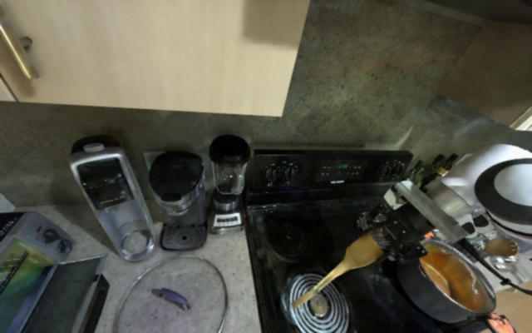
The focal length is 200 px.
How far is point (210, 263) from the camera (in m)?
0.703
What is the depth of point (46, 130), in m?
0.588
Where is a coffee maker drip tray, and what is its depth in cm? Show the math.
Pixel: (184, 235)
Edge pixels: (183, 225), (184, 247)
Apparent span = √((184 − 183)² + (247 − 225)²) = 22 px
Actual span ≈ 8.9 cm
Depth = focal length × actual span / apparent span = 200 × 8.9 / 22 = 80.9 cm
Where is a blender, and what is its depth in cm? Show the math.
Pixel: (229, 151)
Edge pixels: (207, 151), (250, 151)
Apparent span = 250 − 207 = 43 px
Actual span ≈ 13.8 cm
Depth = focal length × actual span / apparent span = 200 × 13.8 / 43 = 64.2 cm
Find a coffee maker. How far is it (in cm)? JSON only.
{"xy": [174, 172], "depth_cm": 58.6}
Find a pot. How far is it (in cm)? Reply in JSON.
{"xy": [445, 310], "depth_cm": 60.4}
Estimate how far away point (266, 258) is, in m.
0.719
